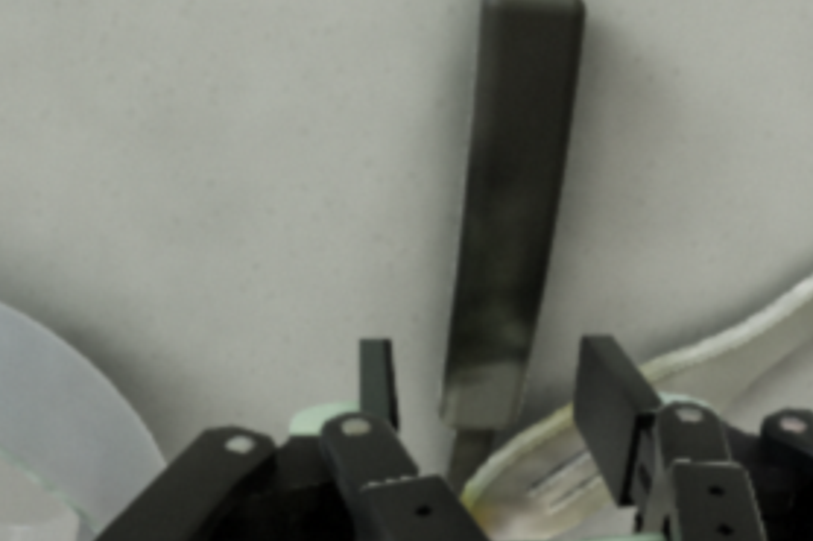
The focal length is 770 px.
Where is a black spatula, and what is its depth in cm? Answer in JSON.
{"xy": [533, 118], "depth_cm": 16.6}
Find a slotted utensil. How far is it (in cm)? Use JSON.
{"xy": [703, 369], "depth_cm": 20.2}
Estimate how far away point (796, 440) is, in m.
0.11
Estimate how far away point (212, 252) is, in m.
0.20
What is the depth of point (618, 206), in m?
0.19
